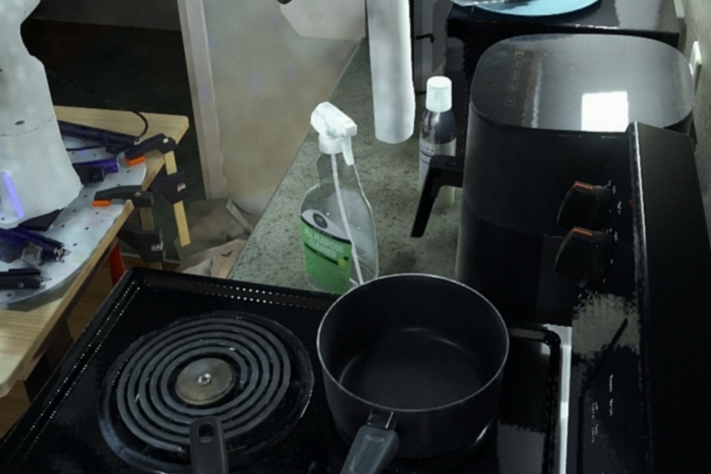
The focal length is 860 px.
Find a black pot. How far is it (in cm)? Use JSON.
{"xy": [418, 375], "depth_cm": 94.0}
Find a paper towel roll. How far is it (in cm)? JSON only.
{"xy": [392, 128], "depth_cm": 108.4}
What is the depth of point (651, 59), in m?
1.058
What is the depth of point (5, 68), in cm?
120.3
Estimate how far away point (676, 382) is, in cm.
56.9
